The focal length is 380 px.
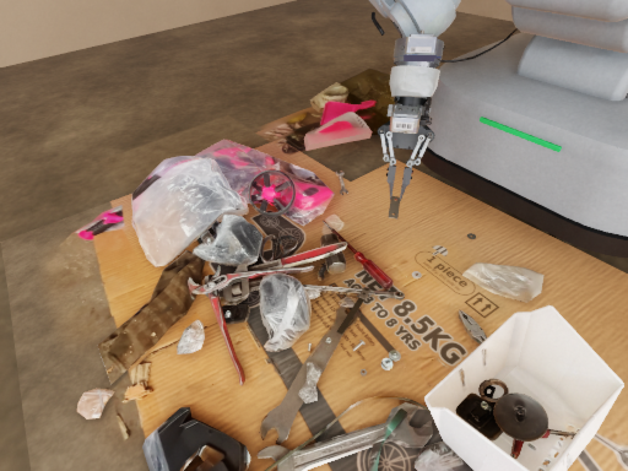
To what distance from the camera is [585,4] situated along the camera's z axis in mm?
517

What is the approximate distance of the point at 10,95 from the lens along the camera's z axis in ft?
5.32

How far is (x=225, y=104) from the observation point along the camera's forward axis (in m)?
1.43

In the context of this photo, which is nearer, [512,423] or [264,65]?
[512,423]

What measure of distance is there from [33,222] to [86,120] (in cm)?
59.2

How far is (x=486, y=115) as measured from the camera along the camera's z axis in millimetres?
741

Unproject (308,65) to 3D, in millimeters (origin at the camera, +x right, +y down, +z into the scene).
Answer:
(-25, -757, 1696)

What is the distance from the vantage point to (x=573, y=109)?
2.153 ft

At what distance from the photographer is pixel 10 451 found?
55.6cm

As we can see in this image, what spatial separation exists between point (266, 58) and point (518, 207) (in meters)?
1.45

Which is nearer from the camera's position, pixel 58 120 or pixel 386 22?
pixel 58 120

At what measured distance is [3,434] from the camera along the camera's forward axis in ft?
1.89

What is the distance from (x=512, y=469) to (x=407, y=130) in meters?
0.44

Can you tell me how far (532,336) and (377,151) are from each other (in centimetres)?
72.2

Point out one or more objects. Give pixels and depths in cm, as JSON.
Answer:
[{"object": "long brown strip", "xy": [156, 310], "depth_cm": 69.0}, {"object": "red handled screwdriver", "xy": [385, 285], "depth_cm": 71.6}, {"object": "black round disc", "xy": [518, 416], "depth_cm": 47.4}]

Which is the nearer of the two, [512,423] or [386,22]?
[512,423]

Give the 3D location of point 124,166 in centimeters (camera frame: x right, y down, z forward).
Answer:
(-56.6, -20.7, 113.8)

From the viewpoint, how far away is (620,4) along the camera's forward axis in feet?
1.61
